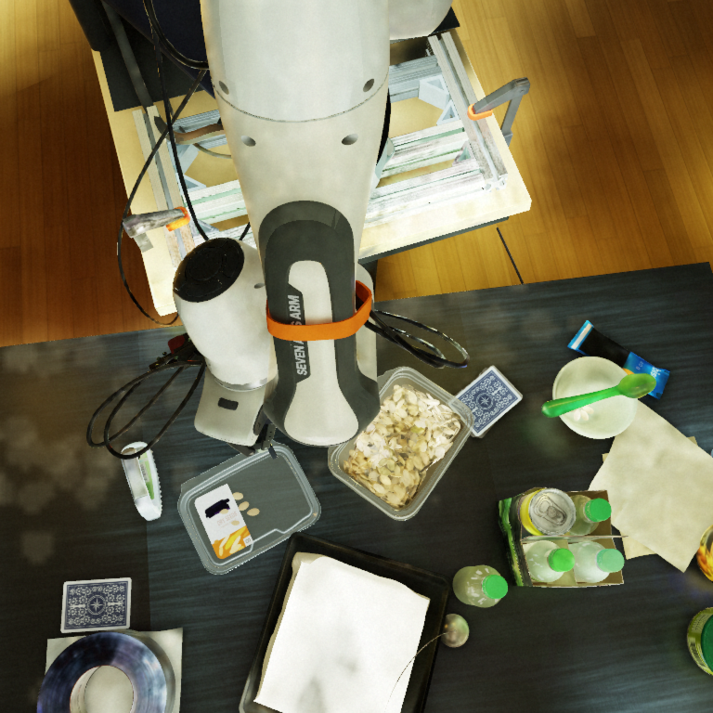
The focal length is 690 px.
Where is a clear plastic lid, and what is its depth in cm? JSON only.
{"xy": [200, 503], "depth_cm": 93.6}
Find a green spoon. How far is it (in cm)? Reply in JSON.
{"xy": [628, 384], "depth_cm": 93.3}
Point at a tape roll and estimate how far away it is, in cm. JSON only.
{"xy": [66, 688], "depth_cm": 82.4}
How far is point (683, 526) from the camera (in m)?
0.93
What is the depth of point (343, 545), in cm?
88.6
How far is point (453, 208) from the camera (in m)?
1.04
